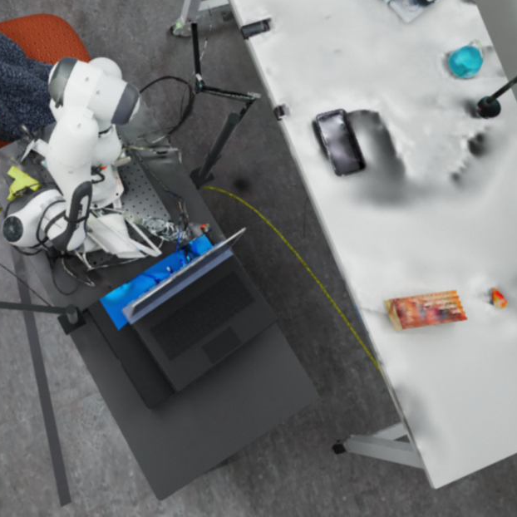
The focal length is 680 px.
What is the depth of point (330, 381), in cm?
291.2
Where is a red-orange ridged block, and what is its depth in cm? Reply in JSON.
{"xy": [435, 312], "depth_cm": 215.8}
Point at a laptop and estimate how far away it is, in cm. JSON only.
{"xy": [189, 332], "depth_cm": 203.1}
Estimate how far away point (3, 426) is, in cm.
269.4
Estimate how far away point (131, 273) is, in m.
2.182
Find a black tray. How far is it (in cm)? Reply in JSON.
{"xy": [348, 162], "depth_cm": 234.3}
